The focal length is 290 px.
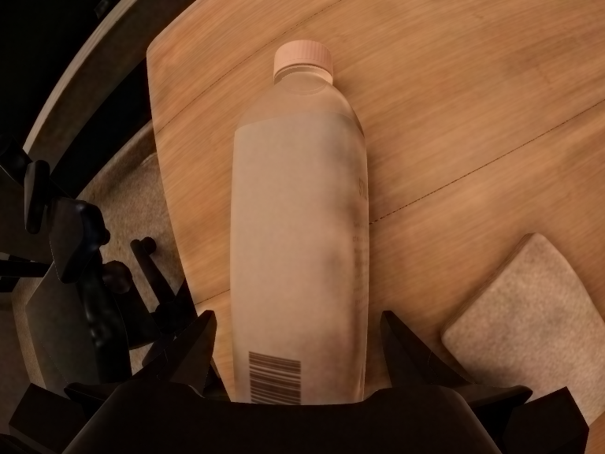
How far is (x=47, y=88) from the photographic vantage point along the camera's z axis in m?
0.565

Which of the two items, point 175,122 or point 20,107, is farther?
point 20,107

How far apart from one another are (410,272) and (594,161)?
0.422 ft

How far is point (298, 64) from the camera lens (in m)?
0.128

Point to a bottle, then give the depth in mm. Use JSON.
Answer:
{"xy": [283, 324], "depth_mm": 106}

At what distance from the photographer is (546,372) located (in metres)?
0.092

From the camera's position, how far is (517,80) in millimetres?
120

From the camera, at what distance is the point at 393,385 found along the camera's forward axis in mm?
114

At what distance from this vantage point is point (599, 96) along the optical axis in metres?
0.095

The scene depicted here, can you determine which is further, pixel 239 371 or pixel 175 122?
pixel 175 122

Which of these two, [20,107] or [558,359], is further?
[20,107]

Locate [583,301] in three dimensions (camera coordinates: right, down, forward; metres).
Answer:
(0.132, 0.035, 0.088)

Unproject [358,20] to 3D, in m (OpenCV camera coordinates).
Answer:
(0.038, -0.140, 0.160)

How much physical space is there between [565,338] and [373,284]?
0.352ft

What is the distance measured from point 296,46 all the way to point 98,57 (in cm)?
57.3

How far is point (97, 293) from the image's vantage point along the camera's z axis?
341mm

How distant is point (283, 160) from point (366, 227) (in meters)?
0.049

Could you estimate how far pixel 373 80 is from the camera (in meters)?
0.155
